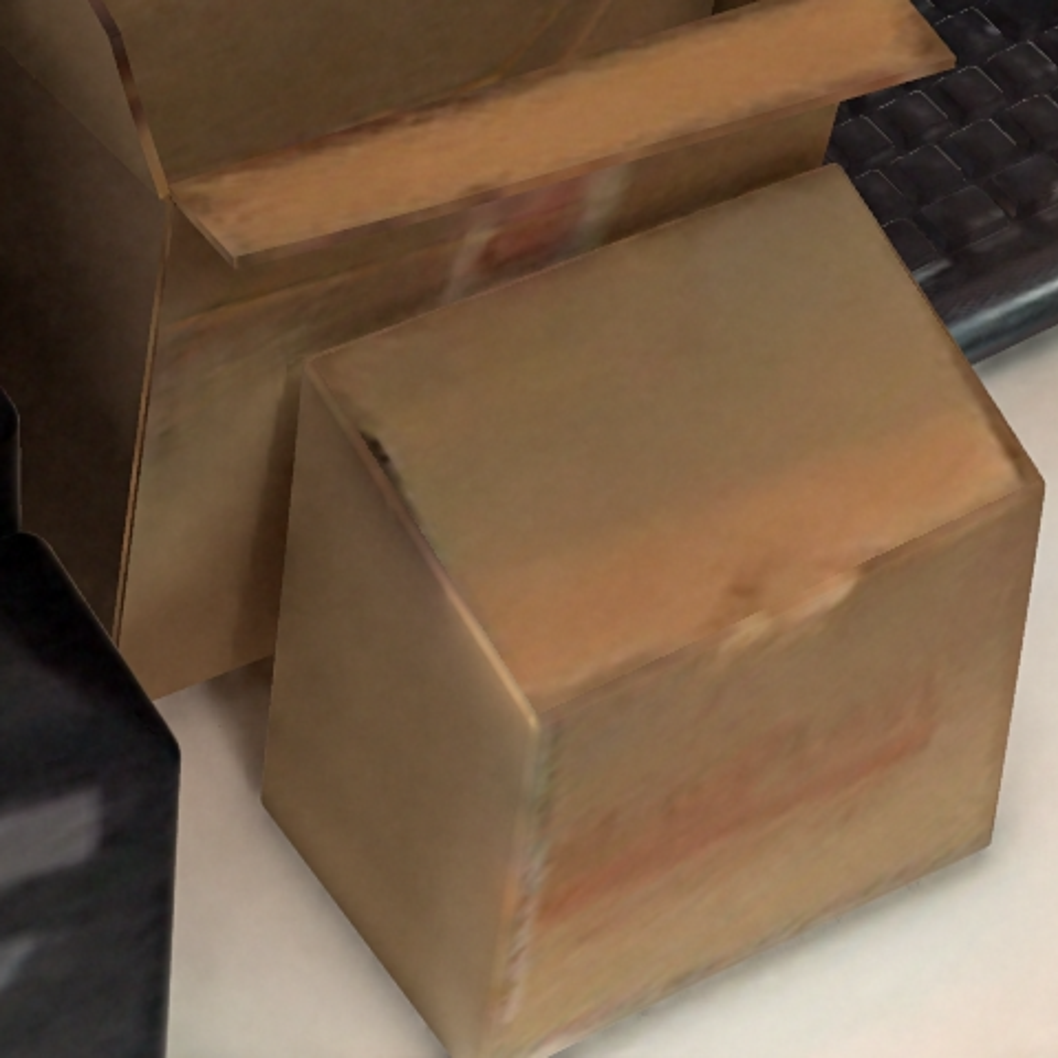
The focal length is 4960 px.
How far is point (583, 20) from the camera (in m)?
1.131
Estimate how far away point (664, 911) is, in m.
1.092
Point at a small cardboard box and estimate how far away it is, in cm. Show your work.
Location: (750, 728)
Opposite edges: (262, 786), (1011, 429)
Span in pixels = sqrt((1011 - 262)**2 + (786 - 429)**2) = 830 px
True span ~ 19.0 cm
Distance from the camera = focal length * true span / span in pixels = 4960 * 19.0 / 830 = 113.5 cm
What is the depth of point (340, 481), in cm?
105.1
